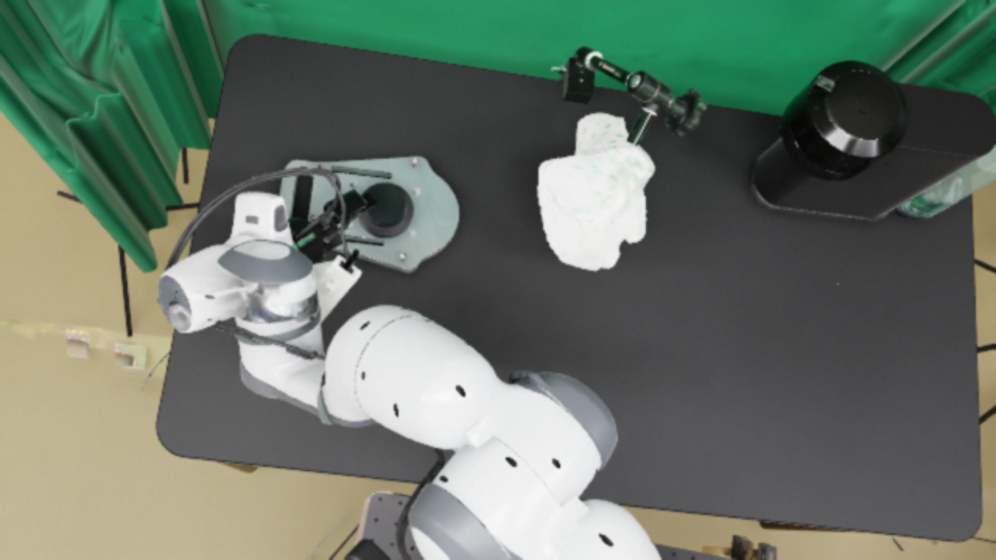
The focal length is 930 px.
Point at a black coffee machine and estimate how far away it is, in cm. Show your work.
Location: (839, 167)
Edges: (779, 131), (980, 157)
Apparent span = √((980 - 779)² + (157 - 131)²) = 203 px
Actual span ≈ 27.7 cm
Distance = focal length · actual span / apparent span = 930 · 27.7 / 203 = 126.9 cm
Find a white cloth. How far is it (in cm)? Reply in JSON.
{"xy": [596, 213], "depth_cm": 131.6}
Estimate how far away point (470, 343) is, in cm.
145.8
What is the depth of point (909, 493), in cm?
149.5
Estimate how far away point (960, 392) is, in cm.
155.0
